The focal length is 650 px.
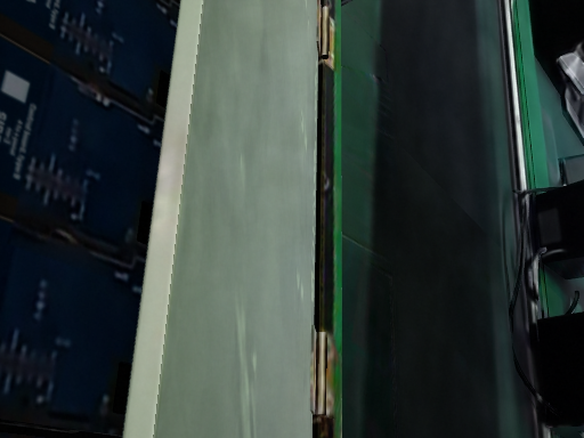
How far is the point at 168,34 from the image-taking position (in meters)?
0.21

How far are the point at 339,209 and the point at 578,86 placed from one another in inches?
42.78

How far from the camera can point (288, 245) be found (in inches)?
5.69

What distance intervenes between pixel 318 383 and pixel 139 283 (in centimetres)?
6.3

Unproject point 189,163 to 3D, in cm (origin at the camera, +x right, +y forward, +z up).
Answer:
(-1.0, 6.6, 0.6)

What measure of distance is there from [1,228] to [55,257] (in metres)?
0.01

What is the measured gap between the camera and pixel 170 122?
6.7 centimetres

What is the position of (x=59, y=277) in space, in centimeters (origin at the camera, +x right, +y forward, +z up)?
(-5.6, 15.7, -1.4)

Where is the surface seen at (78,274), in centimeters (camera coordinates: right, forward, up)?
(-5.3, 16.2, -1.4)

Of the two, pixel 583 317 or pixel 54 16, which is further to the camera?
pixel 583 317

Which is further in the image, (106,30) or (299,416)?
(106,30)

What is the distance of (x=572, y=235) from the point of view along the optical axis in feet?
2.78

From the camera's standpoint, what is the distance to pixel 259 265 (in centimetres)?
10.7

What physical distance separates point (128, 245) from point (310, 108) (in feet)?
0.25

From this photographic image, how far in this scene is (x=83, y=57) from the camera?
0.590 feet

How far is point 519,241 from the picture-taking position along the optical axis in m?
0.86

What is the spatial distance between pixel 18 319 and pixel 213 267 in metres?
0.09

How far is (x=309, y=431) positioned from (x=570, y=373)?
25.48 inches

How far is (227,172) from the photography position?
84 mm

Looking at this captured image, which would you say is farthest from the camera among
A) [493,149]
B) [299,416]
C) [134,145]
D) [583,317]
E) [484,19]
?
[484,19]

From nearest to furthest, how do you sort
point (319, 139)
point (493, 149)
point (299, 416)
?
1. point (299, 416)
2. point (319, 139)
3. point (493, 149)

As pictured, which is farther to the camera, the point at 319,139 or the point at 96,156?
the point at 319,139

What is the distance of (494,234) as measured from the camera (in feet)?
2.58
